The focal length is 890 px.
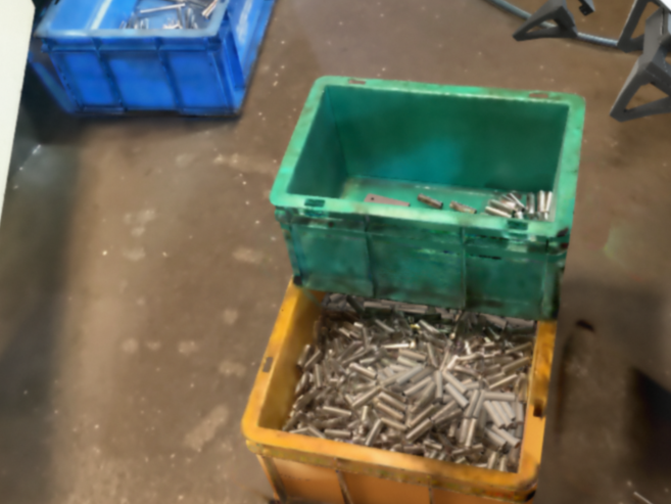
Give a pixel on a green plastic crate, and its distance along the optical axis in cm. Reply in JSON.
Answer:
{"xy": [394, 247], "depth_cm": 95.6}

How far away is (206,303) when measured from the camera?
1.26 meters

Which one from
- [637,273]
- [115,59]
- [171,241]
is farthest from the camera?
[115,59]

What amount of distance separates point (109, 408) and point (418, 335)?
435 millimetres

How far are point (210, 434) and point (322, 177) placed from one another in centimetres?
36.2

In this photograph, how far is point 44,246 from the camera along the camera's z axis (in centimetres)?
137.1

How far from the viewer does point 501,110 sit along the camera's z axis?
1.00 meters

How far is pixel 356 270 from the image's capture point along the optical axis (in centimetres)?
100.8

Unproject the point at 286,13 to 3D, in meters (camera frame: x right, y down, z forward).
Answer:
(-0.093, -0.452, 1.675)

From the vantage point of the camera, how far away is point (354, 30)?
5.308 ft

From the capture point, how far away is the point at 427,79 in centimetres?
150.9

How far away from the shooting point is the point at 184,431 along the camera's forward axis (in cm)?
113.9

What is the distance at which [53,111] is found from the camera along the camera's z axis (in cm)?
157.5

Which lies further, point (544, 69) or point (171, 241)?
point (544, 69)

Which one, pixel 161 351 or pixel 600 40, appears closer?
pixel 161 351

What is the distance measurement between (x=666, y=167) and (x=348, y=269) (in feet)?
1.93

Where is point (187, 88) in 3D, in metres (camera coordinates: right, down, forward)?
(-0.249, -0.274, 1.482)

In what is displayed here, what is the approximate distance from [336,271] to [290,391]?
148 mm

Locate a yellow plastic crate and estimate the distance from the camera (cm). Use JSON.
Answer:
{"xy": [415, 495], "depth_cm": 96.2}
